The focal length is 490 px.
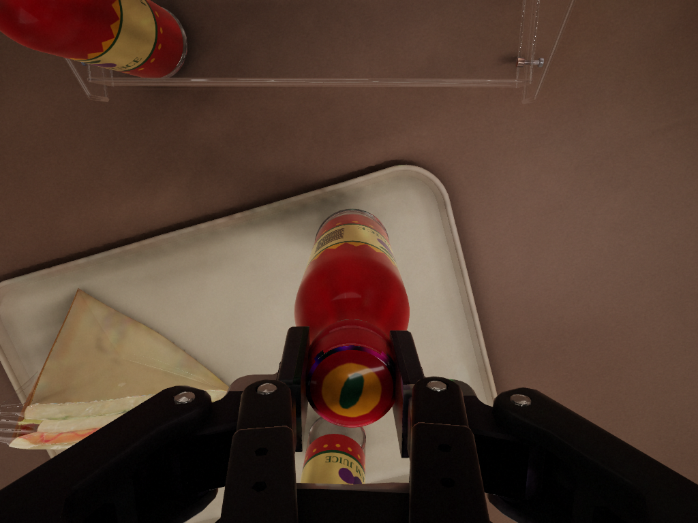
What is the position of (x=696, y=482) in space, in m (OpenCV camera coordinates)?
(0.300, 0.191, 0.422)

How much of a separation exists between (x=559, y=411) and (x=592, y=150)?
302mm

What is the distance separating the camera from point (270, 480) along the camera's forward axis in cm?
8.1

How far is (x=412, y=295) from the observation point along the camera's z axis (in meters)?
0.383

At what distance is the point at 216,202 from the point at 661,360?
0.375 metres

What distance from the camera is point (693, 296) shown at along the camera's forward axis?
0.380 metres

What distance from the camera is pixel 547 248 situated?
0.374m

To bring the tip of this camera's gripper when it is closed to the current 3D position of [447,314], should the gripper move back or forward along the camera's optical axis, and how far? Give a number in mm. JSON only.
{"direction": "forward", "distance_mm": 221}

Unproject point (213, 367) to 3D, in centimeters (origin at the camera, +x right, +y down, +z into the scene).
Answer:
(-11.2, 8.8, 40.5)

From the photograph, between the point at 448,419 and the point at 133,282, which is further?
the point at 133,282

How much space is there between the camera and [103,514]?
0.095m

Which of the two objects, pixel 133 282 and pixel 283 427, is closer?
pixel 283 427

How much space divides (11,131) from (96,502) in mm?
372

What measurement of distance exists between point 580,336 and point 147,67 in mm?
370

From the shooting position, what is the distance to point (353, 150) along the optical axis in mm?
361

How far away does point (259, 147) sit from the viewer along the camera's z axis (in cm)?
36.2

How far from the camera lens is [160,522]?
106 millimetres

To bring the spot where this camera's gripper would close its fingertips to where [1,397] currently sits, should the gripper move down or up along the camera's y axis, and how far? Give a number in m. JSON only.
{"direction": "down", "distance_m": 0.085}

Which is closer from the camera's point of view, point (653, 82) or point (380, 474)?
point (653, 82)

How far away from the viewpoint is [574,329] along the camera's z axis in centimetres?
39.0

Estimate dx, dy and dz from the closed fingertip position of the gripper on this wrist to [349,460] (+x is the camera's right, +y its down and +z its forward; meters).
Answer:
(-0.001, 0.112, 0.189)

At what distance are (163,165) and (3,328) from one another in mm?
193

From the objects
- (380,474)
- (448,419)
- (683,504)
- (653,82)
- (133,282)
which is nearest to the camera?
(683,504)

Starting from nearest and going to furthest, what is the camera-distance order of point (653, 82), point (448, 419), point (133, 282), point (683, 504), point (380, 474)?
point (683, 504), point (448, 419), point (653, 82), point (133, 282), point (380, 474)

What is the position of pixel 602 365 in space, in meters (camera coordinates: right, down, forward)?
(0.206, 0.084, 0.397)

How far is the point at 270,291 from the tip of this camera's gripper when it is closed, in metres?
0.230

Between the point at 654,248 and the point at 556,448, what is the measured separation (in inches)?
13.21
